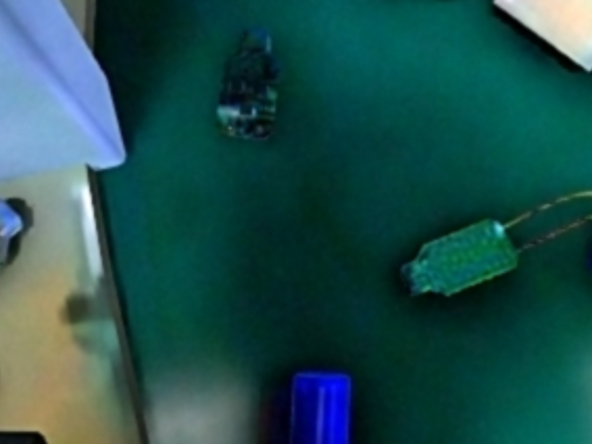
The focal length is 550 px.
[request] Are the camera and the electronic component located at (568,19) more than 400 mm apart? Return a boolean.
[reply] False
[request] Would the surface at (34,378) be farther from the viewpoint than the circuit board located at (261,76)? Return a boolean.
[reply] False
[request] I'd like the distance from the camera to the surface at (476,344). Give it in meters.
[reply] Close to 0.198 m.
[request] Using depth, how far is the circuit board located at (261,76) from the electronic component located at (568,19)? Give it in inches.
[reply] The distance is about 4.6 in.
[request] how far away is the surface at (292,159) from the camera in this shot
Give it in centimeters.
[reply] Somewhere near 20.4 cm.
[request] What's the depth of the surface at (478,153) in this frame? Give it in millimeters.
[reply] It's roughly 209 mm from the lens.
